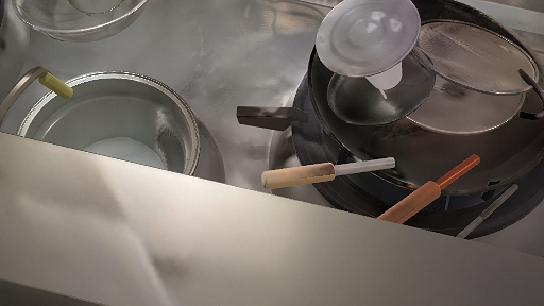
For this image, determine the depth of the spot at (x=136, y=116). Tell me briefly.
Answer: From the lens, the spot at (x=136, y=116) is about 6.0 ft away.
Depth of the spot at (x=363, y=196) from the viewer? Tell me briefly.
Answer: The camera is separated from the spot at (x=363, y=196) by 5.5 ft.
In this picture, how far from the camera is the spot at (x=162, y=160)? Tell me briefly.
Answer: From where the picture was taken, the spot at (x=162, y=160) is about 6.0 ft away.
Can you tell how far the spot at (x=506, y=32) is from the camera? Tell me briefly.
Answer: The estimated depth of the spot at (x=506, y=32) from the camera is 6.0 ft.
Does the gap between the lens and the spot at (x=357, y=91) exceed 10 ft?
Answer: Nope.
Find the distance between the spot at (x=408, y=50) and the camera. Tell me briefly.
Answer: The spot at (x=408, y=50) sits 5.1 ft from the camera.
